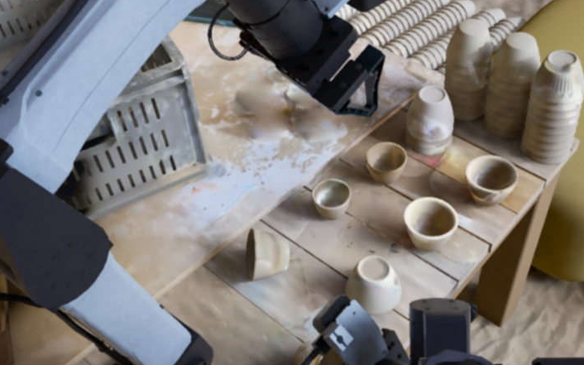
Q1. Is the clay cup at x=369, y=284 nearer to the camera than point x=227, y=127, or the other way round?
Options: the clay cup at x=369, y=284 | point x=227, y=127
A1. the clay cup at x=369, y=284

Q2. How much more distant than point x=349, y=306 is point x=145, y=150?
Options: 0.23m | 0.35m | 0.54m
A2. 0.35m

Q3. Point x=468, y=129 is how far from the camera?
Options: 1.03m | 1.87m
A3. 1.03m

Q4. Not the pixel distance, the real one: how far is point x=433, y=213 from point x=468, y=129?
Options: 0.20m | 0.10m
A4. 0.20m

